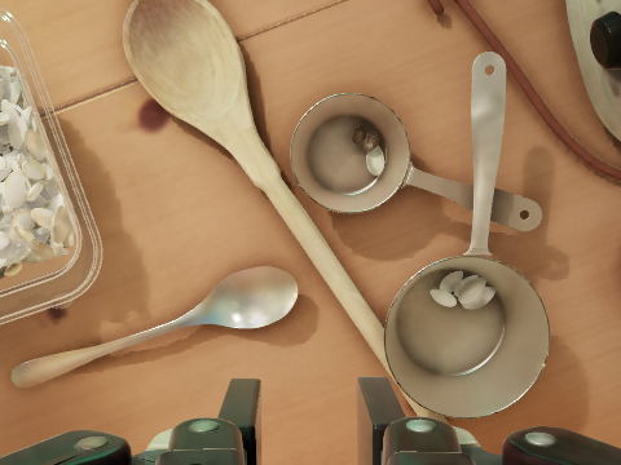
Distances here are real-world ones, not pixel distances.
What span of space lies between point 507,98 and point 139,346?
24.5 centimetres

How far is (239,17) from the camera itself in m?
0.423

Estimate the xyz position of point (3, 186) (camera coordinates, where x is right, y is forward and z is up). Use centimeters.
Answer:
(-15.0, 37.9, 2.2)

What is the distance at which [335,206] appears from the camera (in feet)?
1.346

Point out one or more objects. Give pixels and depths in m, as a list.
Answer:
- metal measuring cup [512, 342]: 0.429 m
- metal spoon [232, 309]: 0.434 m
- wooden spoon [180, 36]: 0.416 m

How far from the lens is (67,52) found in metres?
0.422

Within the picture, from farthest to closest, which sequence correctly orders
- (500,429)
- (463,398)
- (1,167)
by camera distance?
(500,429) > (463,398) > (1,167)

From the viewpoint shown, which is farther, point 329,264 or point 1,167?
point 329,264

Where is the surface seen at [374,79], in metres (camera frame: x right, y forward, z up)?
(0.035, 0.428, 0.083)

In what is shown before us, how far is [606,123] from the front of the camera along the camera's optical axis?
416 millimetres

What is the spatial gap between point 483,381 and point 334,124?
0.161m

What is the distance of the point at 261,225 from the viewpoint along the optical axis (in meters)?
0.433

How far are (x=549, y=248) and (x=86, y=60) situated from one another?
10.77 inches

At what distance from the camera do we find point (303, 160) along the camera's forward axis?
42.2cm

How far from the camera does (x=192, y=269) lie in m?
0.434

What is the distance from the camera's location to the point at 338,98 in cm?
40.3

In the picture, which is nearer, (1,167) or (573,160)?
(1,167)

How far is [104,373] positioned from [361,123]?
20.0cm
